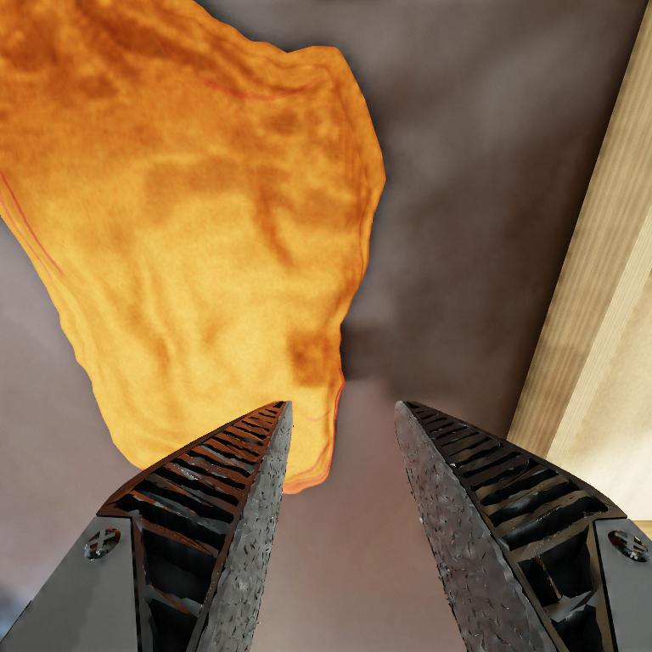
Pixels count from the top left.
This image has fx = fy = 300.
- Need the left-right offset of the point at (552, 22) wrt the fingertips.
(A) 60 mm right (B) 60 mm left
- (A)
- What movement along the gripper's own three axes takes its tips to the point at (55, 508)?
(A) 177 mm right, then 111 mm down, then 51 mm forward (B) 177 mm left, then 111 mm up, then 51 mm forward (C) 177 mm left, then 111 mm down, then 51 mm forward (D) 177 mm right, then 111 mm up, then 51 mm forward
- (C)
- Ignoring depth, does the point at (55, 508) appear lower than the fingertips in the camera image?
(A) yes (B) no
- (A)
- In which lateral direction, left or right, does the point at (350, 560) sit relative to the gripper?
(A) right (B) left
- (A)
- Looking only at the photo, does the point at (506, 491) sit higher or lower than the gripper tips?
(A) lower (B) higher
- (A)
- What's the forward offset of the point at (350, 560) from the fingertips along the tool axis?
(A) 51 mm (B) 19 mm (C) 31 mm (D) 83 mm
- (A)
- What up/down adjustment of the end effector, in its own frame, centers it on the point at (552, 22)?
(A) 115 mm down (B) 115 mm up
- (B)
